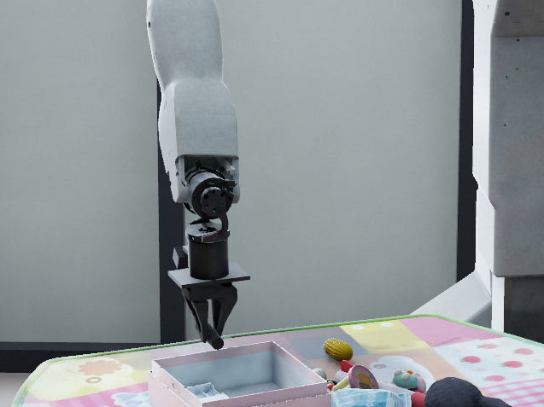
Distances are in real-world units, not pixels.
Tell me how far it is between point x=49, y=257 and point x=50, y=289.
Point x=50, y=289 lies at a distance from point x=49, y=257 of about 0.07 metres.
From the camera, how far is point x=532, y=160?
Point x=532, y=160 lies at roughly 4.06 metres from the camera.
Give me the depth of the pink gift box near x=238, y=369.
The distance between the camera and the pink gift box near x=238, y=369 comes out to 3.82 metres.
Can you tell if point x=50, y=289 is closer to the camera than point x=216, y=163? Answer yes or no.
no
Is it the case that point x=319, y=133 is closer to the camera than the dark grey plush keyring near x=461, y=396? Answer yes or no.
no
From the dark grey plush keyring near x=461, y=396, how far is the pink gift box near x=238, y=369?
Going straight from the dark grey plush keyring near x=461, y=396 to the pink gift box near x=238, y=369 covers 0.36 metres.
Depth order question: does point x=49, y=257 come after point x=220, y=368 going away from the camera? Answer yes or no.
yes
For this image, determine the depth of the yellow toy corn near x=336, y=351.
Seen from the camera, the yellow toy corn near x=336, y=351 lies at a depth of 3.92 metres.
